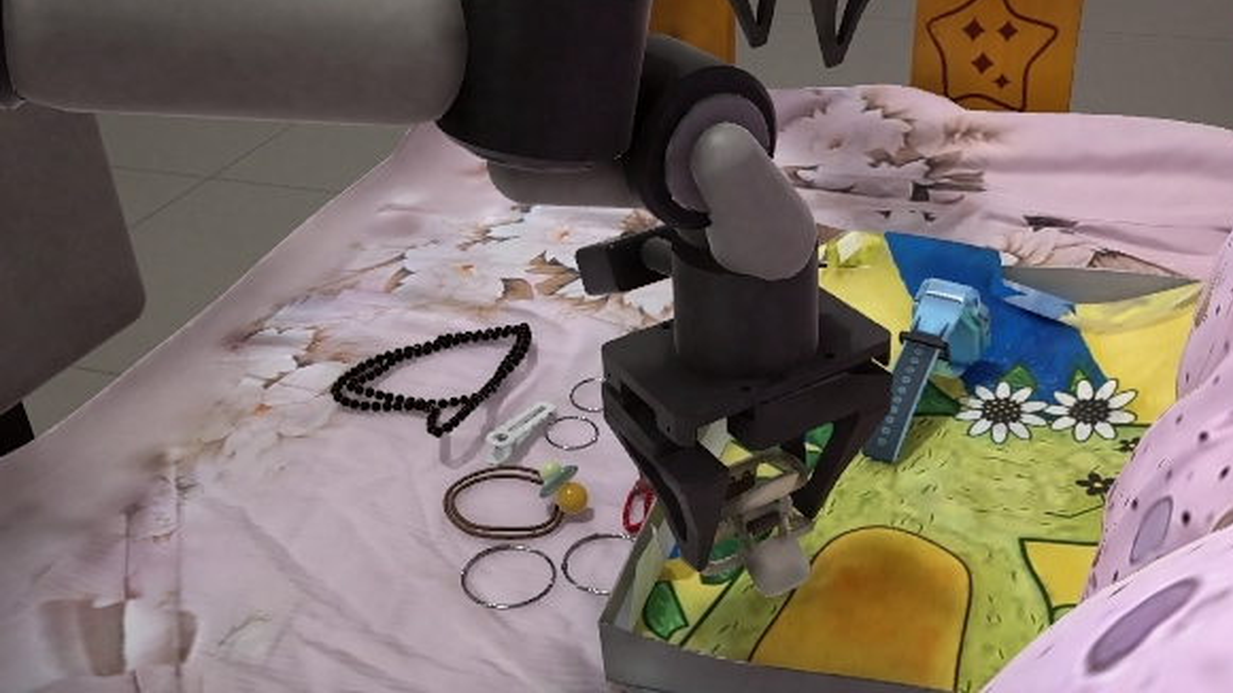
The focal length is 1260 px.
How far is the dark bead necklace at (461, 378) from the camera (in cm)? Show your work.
Actual size: about 9.9 cm
Opposite edges: (361, 410), (522, 360)
Size in pixels = sqrt((522 - 361)^2 + (410 - 360)^2) = 169 px
Depth = focal length * actual size / size in pixels = 1260 * 9.9 / 169 = 73.8 cm
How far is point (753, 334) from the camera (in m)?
0.468
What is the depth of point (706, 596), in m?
0.581
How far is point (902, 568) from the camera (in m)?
0.597
